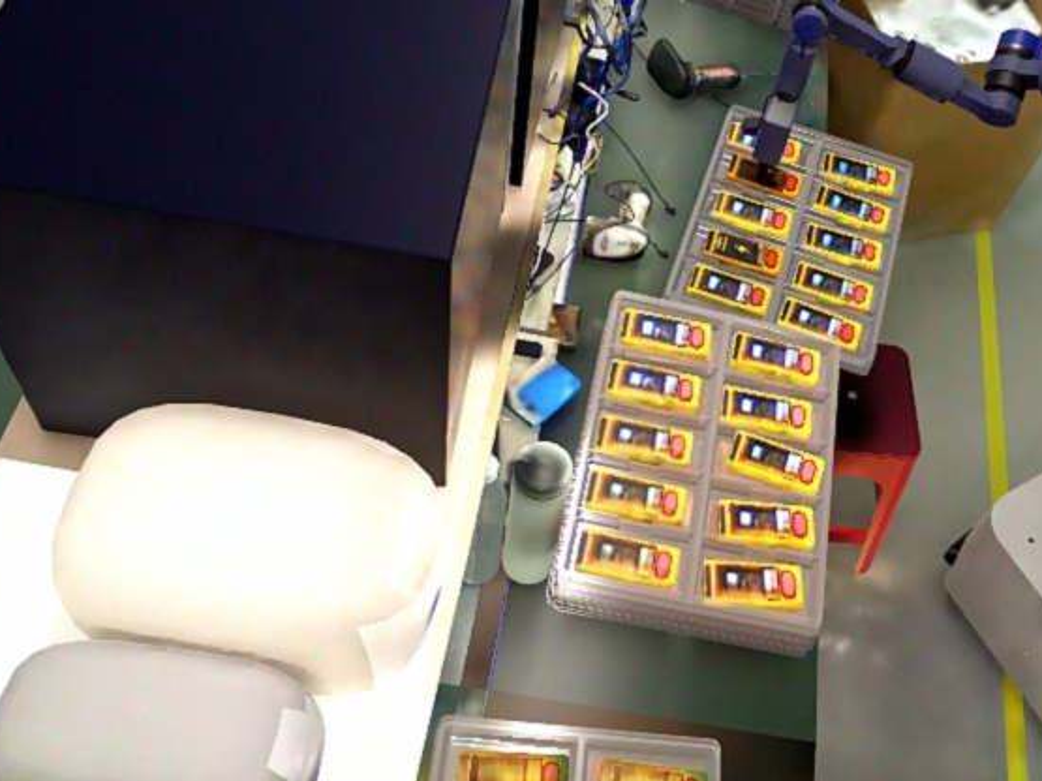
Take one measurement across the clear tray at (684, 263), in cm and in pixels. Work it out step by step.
Physical size ≈ 34.4 cm
Opposite edges: (696, 201), (893, 267)
Size in the image = √((893 − 696)² + (267 − 201)²) = 208 px
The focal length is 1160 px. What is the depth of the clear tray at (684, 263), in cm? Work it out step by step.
Distance from the camera = focal length × physical size / size in the image = 1160 × 34.4 / 208 = 191.8 cm
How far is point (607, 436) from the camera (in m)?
1.559
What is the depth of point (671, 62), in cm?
204.2
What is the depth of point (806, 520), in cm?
154.6
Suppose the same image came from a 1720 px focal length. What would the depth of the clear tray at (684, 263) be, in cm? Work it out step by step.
Distance from the camera = focal length × physical size / size in the image = 1720 × 34.4 / 208 = 284.5 cm
